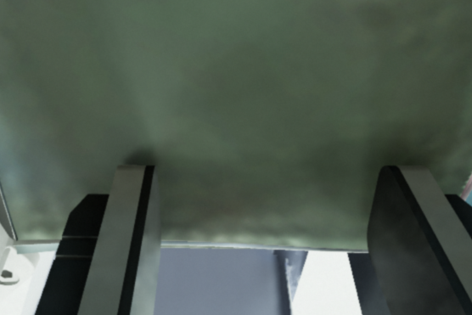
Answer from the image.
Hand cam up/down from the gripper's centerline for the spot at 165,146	Up
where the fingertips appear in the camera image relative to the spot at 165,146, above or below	Below
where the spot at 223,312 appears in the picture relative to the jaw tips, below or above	Below
